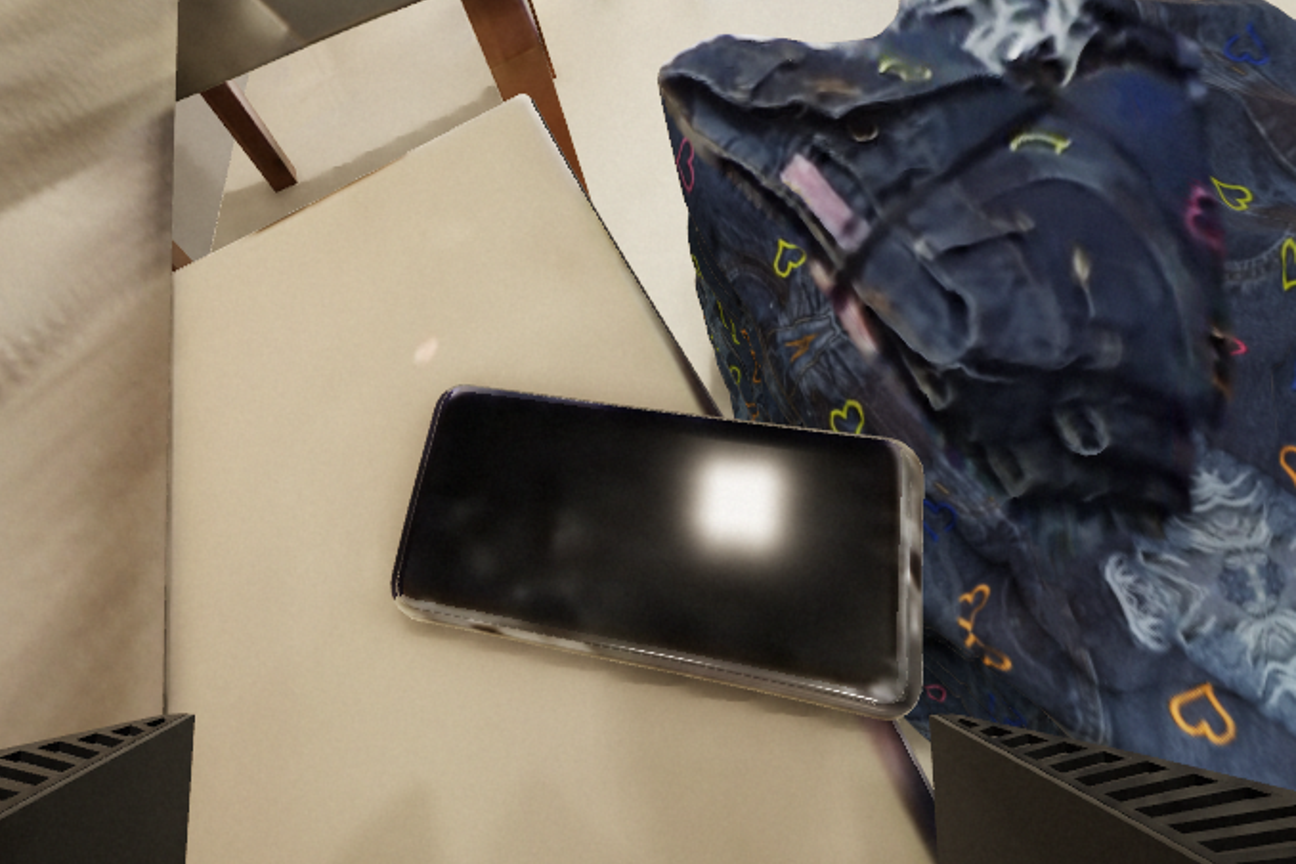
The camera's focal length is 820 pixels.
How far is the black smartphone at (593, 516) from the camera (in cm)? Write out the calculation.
True span ≈ 15.5 cm
Endpoints: (415, 478), (921, 586)
Span in pixels = √((921 - 415)² + (586 - 478)²) = 517 px
Depth = focal length × true span / span in pixels = 820 × 15.5 / 517 = 24.6 cm
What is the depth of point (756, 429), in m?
0.252
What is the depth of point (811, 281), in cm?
51.4
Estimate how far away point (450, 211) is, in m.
0.354
